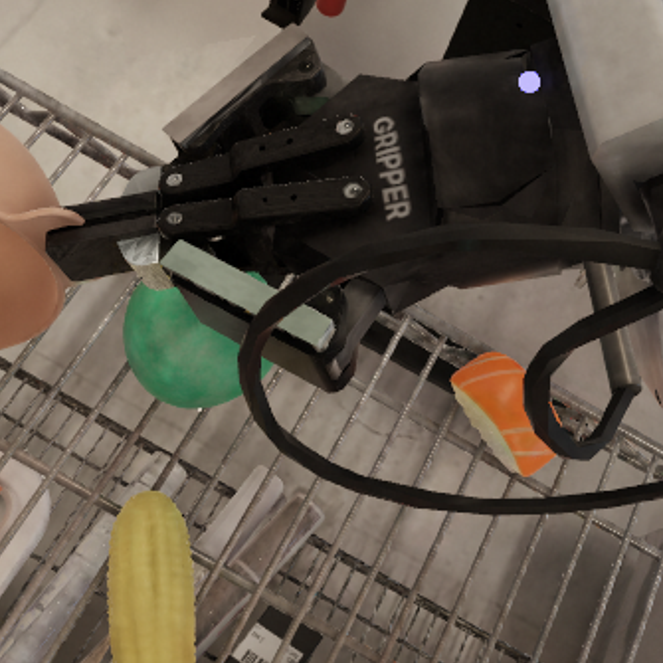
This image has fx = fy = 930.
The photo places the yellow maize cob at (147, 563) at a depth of 36.3 cm.
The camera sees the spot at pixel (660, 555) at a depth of 43.8 cm.
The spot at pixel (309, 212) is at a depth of 27.8 cm.
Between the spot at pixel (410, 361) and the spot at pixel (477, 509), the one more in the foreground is the spot at pixel (477, 509).
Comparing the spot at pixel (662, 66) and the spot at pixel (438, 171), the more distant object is the spot at pixel (438, 171).
